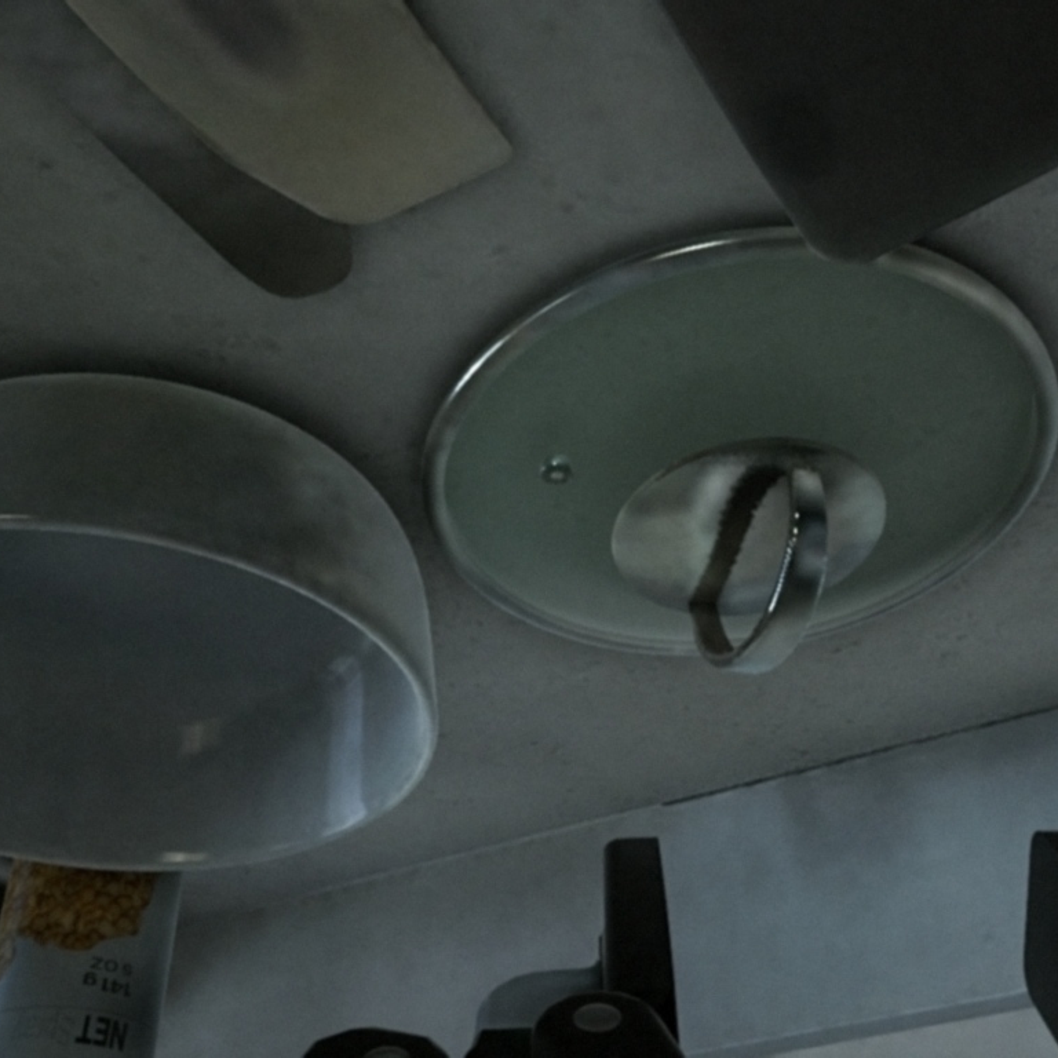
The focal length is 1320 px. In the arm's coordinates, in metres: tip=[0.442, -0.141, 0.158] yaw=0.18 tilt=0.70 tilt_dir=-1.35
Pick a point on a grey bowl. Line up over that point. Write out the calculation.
Grey bowl: at (44, 562)
Going straight down, the gripper lands at: (693, 71)
Gap right in the image ≈ -0.187 m
Gap up in the image ≈ -0.153 m
Image right, in the arm's axes = (cos(yaw), sin(yaw)) = (cos(0.18), sin(0.18)) = (0.984, 0.179)
Image up, in the arm's axes = (-sin(yaw), cos(yaw)) = (-0.179, 0.984)
Move = gap right · image right + gap up · image up = -0.187 · (0.984, 0.179) + (-0.153) · (-0.179, 0.984) = (-0.157, -0.184) m
Goal = tip + move = (0.442, -0.141) + (-0.157, -0.184) = (0.285, -0.325) m
Distance to move = √((-0.157)² + (-0.184)²) = 0.242 m
Lined up before moving (within 0.02 m)? 0.242 ≥ 0.02, so no
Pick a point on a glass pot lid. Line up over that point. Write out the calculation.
Glass pot lid: at (824, 408)
Going straight down, the gripper lands at: (693, 71)
Gap right in the image ≈ 0.035 m
Gap up in the image ≈ -0.084 m
Image right, in the arm's axes = (cos(yaw), sin(yaw)) = (cos(0.18), sin(0.18)) = (0.984, 0.179)
Image up, in the arm's axes = (-sin(yaw), cos(yaw)) = (-0.179, 0.984)
Move = gap right · image right + gap up · image up = 0.035 · (0.984, 0.179) + (-0.084) · (-0.179, 0.984) = (0.049, -0.076) m
Goal = tip + move = (0.442, -0.141) + (0.049, -0.076) = (0.491, -0.217) m
Distance to move = √(0.049² + (-0.076)²) = 0.090 m
Lined up before moving (within 0.02 m)? 0.090 ≥ 0.02, so no
